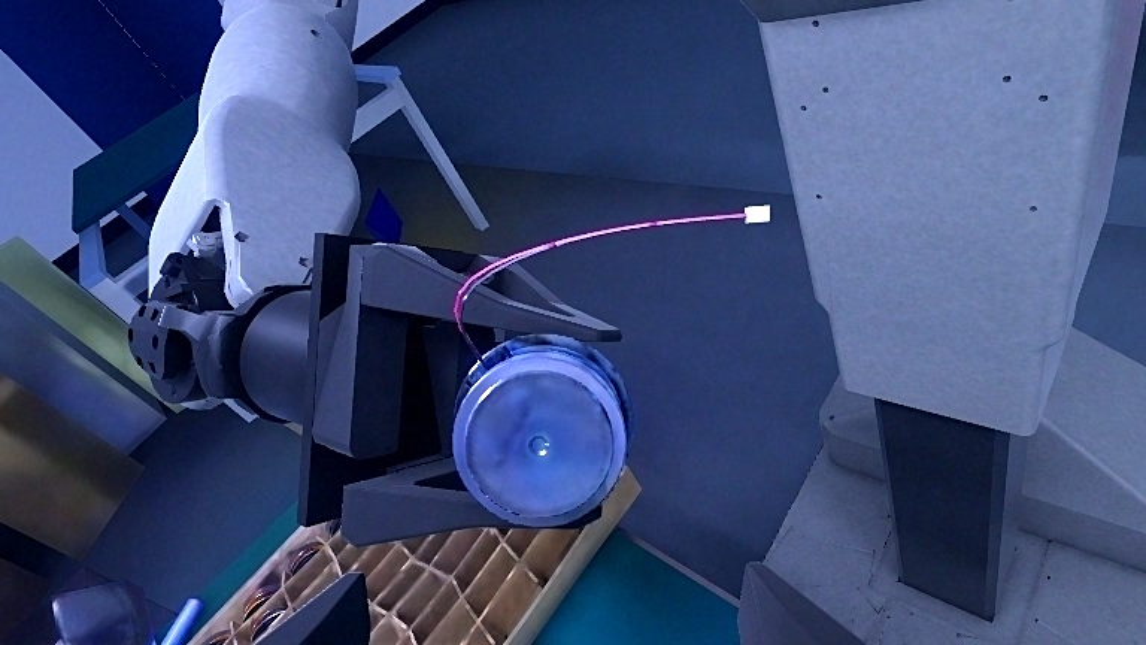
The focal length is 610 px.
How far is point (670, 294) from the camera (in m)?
1.954
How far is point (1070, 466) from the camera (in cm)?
79.1
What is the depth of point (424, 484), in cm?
20.7
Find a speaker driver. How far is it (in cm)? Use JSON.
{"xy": [555, 430], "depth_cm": 15.6}
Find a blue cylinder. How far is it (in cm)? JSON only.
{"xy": [188, 617], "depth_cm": 71.7}
